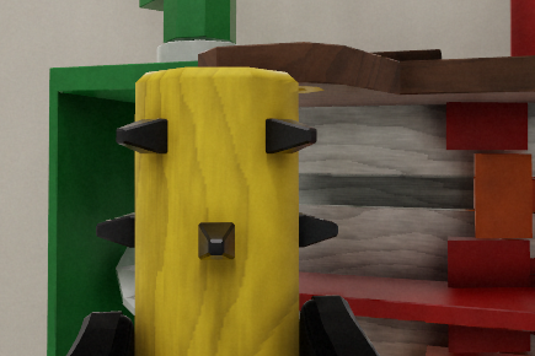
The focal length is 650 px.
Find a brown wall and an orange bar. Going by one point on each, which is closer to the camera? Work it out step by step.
Brown wall: pixel (336, 71), depth ≈ 11.3 cm
Orange bar: pixel (506, 211), depth ≈ 15.3 cm
Depths: 11.3 < 15.3
Closer: brown wall
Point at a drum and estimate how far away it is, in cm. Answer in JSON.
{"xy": [221, 348], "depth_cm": 8.0}
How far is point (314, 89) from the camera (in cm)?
12.2
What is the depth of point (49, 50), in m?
0.303
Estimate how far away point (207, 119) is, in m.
0.081
